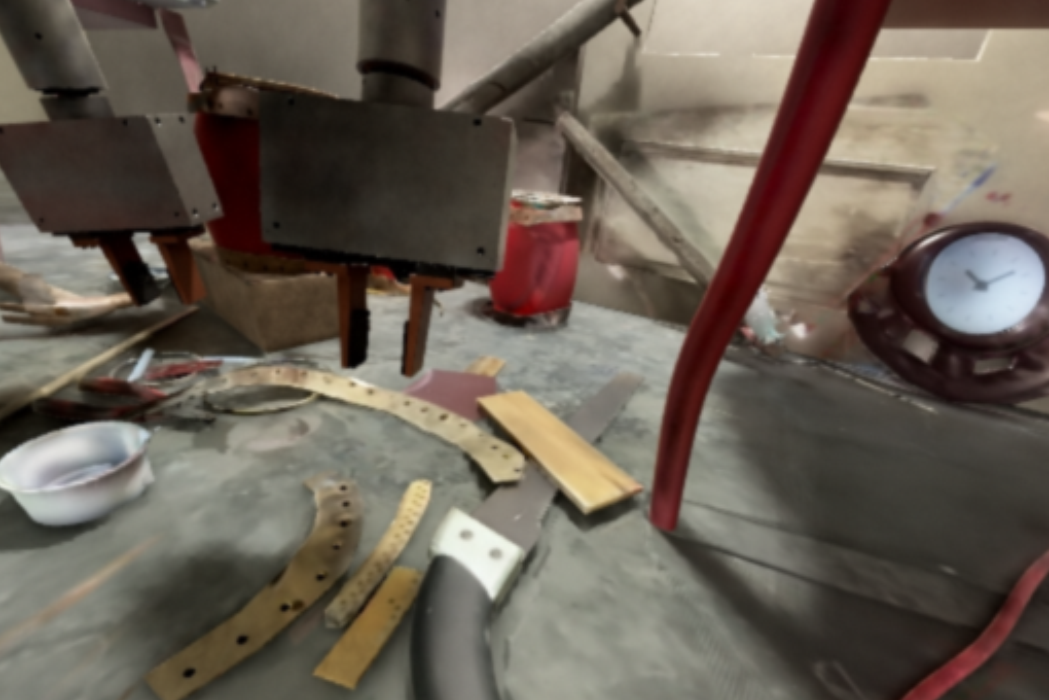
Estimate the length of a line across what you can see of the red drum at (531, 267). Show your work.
True size ≈ 26.1 cm
Endpoints: (522, 326), (544, 193)
Size in the image = √((544 − 522)² + (326 − 193)²) = 135 px
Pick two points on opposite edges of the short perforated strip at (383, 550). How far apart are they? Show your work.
True size ≈ 14.1 cm
Endpoints: (332, 627), (430, 481)
Size in the image = √((430 − 332)² + (627 − 481)²) = 176 px
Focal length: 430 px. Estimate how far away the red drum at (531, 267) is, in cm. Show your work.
Distance = focal length × true size / size in the image = 430 × 26.1 / 135 = 83.1 cm
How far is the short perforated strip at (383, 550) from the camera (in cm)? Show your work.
Distance = focal length × true size / size in the image = 430 × 14.1 / 176 = 34.4 cm
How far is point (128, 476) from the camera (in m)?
0.338
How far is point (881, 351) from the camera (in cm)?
75.0
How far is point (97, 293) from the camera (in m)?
0.736
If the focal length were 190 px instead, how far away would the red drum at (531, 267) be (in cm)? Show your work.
Distance = focal length × true size / size in the image = 190 × 26.1 / 135 = 36.7 cm
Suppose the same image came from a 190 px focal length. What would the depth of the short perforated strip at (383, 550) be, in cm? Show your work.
Distance = focal length × true size / size in the image = 190 × 14.1 / 176 = 15.2 cm
